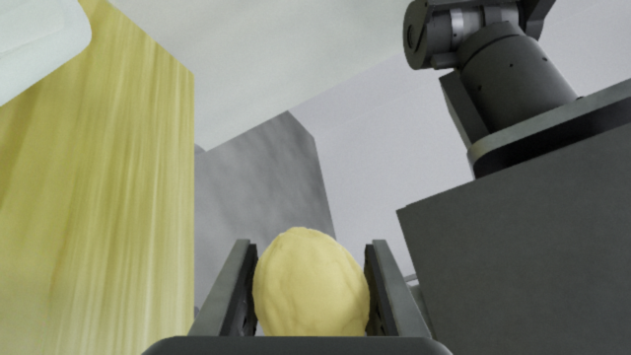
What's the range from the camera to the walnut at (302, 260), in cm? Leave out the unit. 8.7
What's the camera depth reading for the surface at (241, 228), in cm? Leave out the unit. 185.7
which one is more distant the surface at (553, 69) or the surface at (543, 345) surface at (553, 69)
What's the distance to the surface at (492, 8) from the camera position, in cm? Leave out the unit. 42.4
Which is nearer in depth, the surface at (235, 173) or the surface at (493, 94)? surface at (493, 94)
